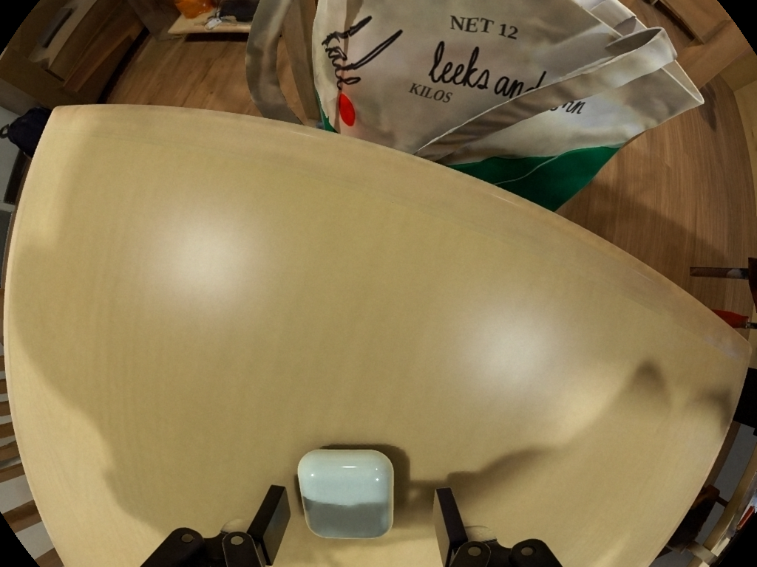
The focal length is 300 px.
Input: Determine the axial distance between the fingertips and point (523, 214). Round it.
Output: 1 cm
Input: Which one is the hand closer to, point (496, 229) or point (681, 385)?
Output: point (496, 229)
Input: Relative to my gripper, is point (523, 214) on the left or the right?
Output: right
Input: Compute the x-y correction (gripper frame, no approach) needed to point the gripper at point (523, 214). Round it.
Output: right by 8 cm / up by 14 cm
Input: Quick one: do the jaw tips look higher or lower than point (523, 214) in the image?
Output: lower
